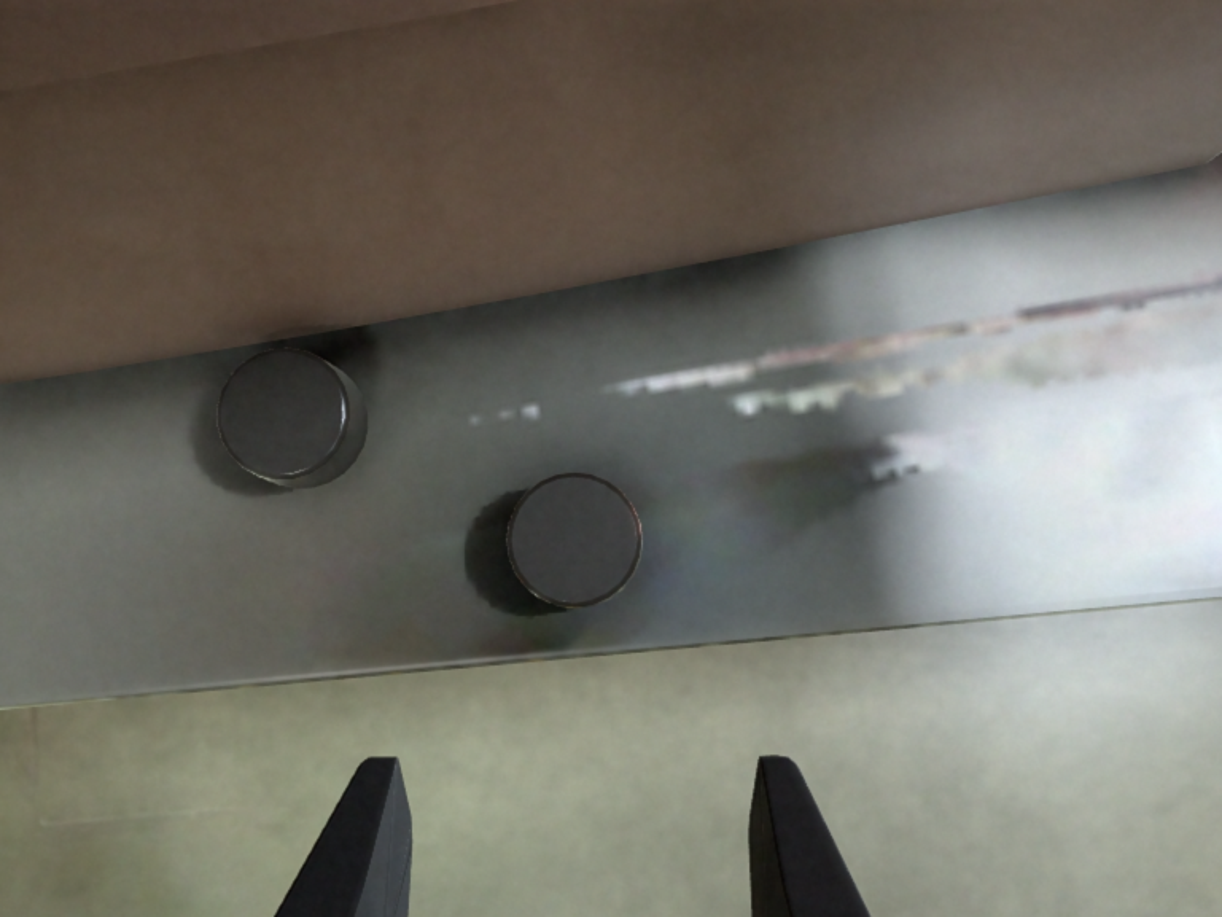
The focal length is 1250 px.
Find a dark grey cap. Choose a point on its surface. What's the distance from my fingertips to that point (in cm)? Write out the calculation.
Where the fingertips would meet: at (579, 788), depth ≈ 12.1 cm
Dark grey cap: at (315, 421), depth ≈ 15.6 cm
Forward = object depth - fingertip depth = 15.6 - 12.1 = 3.5 cm
Right of the fingertips ≈ -3.4 cm
Down from the fingertips ≈ -3.7 cm
Distance = √(forward² + right² + down²) = √(3.5² + (-3.4)² + (-3.7)²) = 6.1 cm
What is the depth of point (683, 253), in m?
0.16
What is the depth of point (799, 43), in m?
0.10
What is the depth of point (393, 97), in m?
0.10
